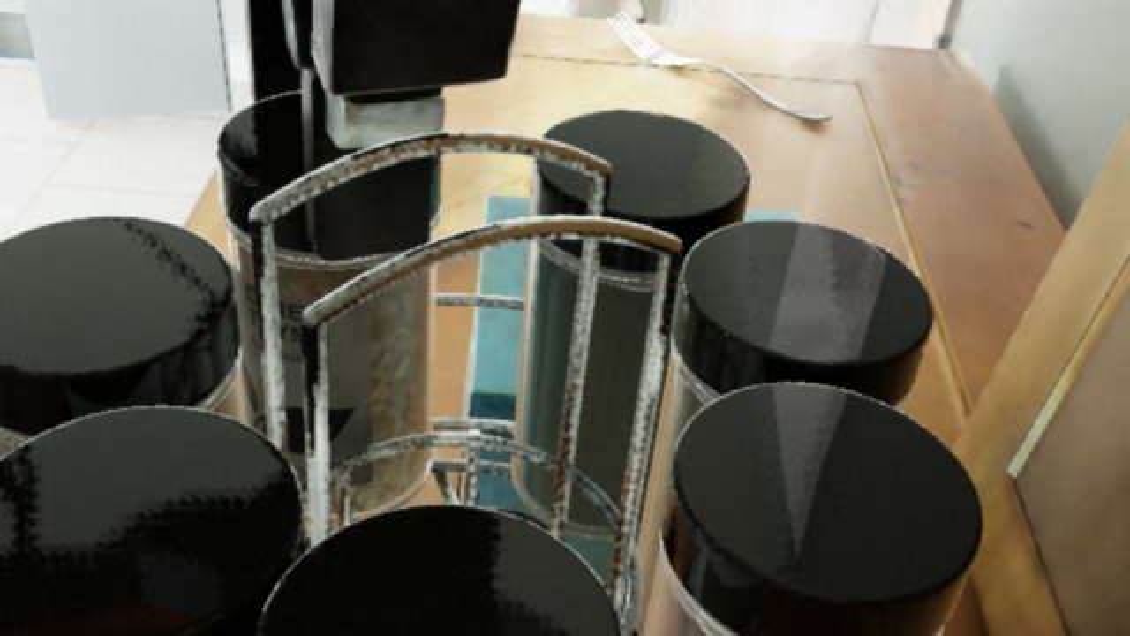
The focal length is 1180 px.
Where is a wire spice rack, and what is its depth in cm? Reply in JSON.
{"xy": [371, 281], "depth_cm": 15.8}
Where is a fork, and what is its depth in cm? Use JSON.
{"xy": [664, 59], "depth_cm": 82.7}
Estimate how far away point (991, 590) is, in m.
0.445
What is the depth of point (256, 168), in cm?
22.2
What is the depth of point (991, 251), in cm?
66.1
